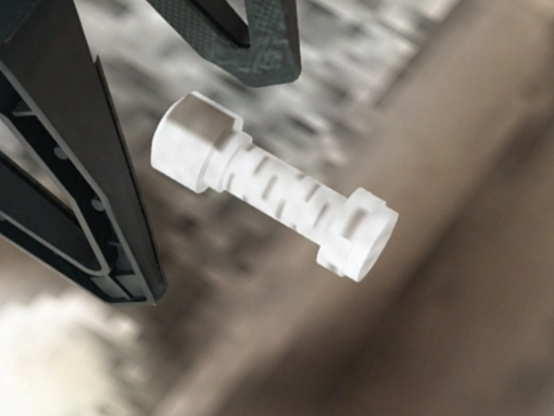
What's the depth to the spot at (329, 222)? roughly 37.4 centimeters
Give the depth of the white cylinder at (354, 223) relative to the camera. roughly 37.0 centimeters
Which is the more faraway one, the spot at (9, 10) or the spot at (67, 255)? the spot at (67, 255)
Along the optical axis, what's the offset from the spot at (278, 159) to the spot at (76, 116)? roughly -8.3 centimeters
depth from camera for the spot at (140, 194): roughly 32.7 centimeters
